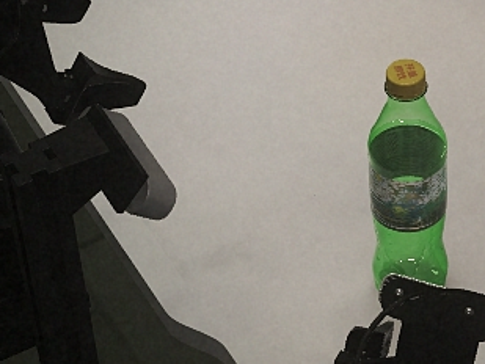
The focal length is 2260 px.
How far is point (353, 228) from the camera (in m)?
1.912
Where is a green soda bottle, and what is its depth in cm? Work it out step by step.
Pixel: (401, 162)
Opposite edges: (369, 186), (447, 185)
Span in the image = sqrt((447 - 369)**2 + (186 - 185)**2) = 78 px
True span ~ 6.1 cm
Distance from the camera = focal length * true span / span in the image = 2260 * 6.1 / 78 = 176.7 cm
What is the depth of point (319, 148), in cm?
198.0
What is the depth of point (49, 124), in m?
2.007
